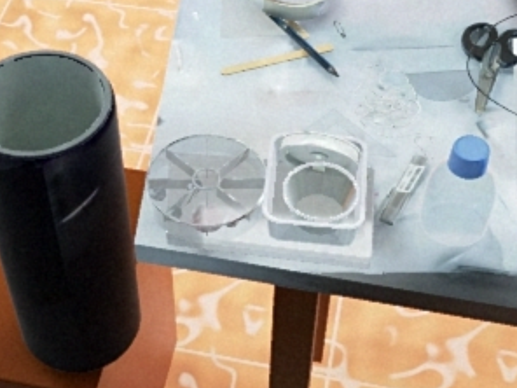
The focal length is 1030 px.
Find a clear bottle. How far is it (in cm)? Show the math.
Location: (449, 214)
Edges: (422, 196), (492, 211)
Apparent size = sqrt((492 - 422)^2 + (211 - 196)^2) = 72 px
True size ≈ 5.4 cm
Depth = focal length * true size / apparent size = 1030 * 5.4 / 72 = 77.2 cm
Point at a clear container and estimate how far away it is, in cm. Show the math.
Location: (323, 187)
Edges: (283, 193), (359, 193)
Apparent size = 359 - 283 = 76 px
True size ≈ 6.0 cm
Depth = focal length * true size / apparent size = 1030 * 6.0 / 76 = 81.3 cm
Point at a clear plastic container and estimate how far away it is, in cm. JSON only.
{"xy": [254, 240], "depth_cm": 82.9}
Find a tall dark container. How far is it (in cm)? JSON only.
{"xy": [58, 114], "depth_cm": 102.1}
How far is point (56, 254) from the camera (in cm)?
97.7
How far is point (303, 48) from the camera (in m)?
0.99
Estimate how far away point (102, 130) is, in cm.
89.9
